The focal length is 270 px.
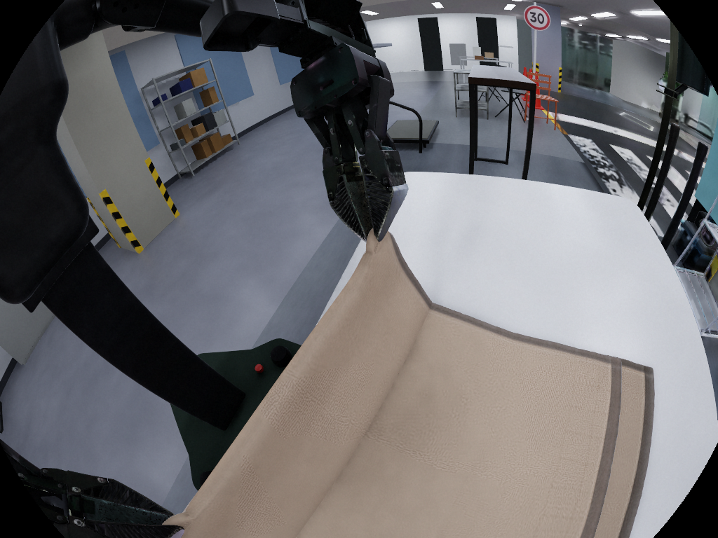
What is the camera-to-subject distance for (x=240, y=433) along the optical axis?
0.497ft

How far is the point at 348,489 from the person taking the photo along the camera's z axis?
0.598ft

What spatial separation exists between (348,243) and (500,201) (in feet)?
4.260

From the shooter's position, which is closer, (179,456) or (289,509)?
(289,509)

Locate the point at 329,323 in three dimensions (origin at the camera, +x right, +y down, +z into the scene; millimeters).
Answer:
(-23, 44, 214)

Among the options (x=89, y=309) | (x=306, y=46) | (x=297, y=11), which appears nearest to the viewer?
(x=297, y=11)

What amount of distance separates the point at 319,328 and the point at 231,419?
2.437 feet

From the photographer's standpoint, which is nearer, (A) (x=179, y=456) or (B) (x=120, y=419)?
(A) (x=179, y=456)

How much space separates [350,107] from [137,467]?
5.554 feet

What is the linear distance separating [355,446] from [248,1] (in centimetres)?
35.9

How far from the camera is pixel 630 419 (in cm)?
15.7

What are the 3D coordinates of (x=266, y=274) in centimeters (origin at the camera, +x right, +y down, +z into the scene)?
(-57.2, 3.7, 164.1)

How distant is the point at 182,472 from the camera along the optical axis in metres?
0.807

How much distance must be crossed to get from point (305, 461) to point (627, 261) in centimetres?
52.3

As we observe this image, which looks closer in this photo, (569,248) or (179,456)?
(569,248)

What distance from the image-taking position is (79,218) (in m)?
0.206

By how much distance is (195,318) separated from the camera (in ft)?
4.843

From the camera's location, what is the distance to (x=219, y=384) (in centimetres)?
65.6

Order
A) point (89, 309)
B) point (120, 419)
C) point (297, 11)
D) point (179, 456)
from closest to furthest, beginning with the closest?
point (297, 11) < point (89, 309) < point (179, 456) < point (120, 419)

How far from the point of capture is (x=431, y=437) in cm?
21.1

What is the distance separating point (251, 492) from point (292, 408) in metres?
0.076

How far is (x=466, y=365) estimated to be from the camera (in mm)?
257

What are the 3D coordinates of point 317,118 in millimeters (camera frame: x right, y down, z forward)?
(-41, -150, 244)
